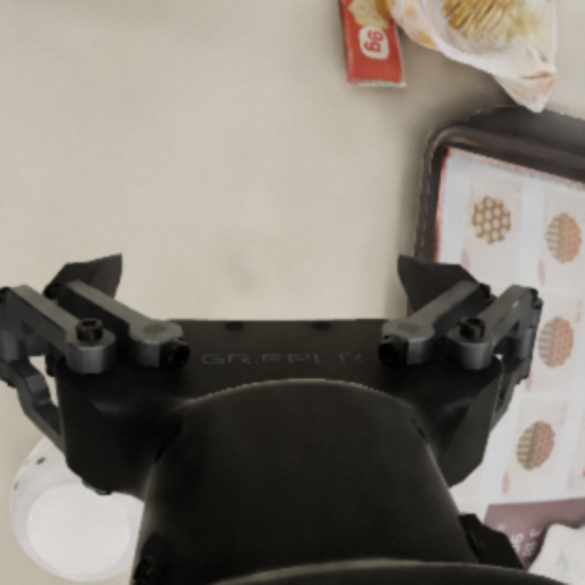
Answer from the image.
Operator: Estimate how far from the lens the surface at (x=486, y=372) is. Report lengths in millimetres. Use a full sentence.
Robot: The depth of the surface at (x=486, y=372) is 121 mm.
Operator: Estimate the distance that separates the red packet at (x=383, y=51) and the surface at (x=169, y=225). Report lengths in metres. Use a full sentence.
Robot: Measured in 3D, the distance from the red packet at (x=383, y=51) to the surface at (x=169, y=225) is 0.204 m.
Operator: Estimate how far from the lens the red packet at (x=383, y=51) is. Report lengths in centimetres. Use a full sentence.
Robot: The red packet at (x=383, y=51) is at a depth of 42.5 cm.
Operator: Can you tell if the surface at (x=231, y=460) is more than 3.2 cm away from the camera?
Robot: Yep
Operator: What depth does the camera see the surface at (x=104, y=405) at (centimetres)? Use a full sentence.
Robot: The range from the camera to the surface at (x=104, y=405) is 10.7 cm.
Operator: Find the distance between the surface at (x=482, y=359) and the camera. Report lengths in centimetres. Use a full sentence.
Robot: The surface at (x=482, y=359) is at a depth of 12.0 cm.
